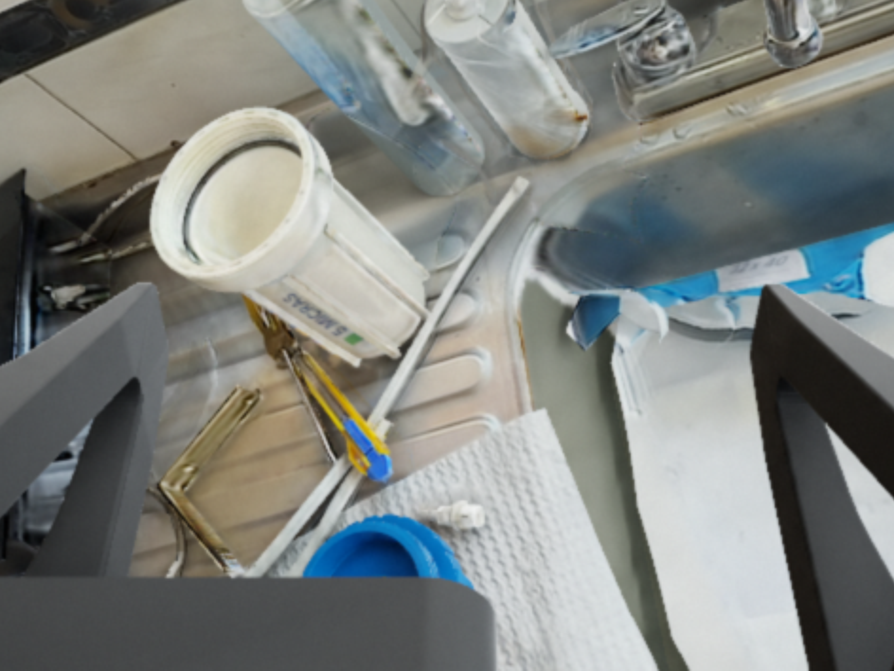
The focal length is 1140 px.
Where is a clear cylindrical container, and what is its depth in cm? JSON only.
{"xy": [355, 50], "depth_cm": 68.3}
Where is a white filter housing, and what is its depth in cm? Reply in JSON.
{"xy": [256, 184], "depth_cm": 72.8}
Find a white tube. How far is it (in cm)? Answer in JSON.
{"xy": [463, 268], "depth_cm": 78.7}
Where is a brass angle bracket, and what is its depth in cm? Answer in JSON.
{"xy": [228, 425], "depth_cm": 81.5}
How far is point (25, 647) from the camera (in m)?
0.088
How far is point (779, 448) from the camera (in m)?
0.159
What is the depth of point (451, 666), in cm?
8.6
